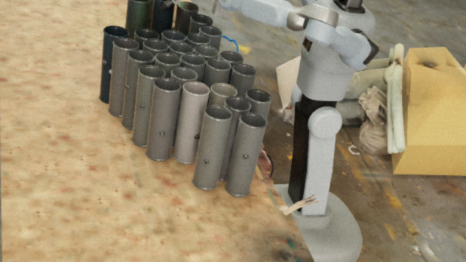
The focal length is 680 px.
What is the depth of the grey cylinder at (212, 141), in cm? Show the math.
Physical span ≈ 28.2 cm
Edges: (204, 190), (219, 105)
Span in the image = √((219 - 204)² + (190 - 105)²) = 86 px
Distance = focal length × physical span / span in the image = 680 × 28.2 / 86 = 223.0 cm
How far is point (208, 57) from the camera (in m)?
2.378
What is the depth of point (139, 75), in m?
2.194
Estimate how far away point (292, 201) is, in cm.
317.7
